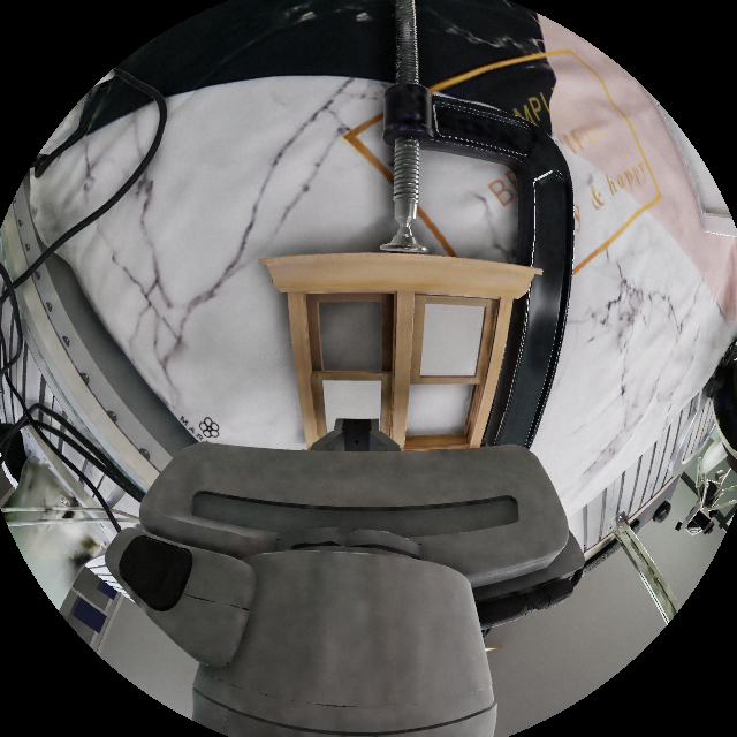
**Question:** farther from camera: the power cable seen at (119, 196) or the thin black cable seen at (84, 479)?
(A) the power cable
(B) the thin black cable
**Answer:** B

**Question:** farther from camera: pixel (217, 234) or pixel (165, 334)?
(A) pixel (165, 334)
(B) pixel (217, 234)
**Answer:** A

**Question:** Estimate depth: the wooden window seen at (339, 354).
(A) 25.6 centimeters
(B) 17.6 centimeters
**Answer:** B

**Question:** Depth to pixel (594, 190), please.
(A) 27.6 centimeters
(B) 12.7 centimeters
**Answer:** B

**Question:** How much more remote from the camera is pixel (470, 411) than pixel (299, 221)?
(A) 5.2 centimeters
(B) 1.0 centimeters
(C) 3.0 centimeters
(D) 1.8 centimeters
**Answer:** A

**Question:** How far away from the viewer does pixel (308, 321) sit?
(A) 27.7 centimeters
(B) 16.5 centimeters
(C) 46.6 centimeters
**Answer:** B

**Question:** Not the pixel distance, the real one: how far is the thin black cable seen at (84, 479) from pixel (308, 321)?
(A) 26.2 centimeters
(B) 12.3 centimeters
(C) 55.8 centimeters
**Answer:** A

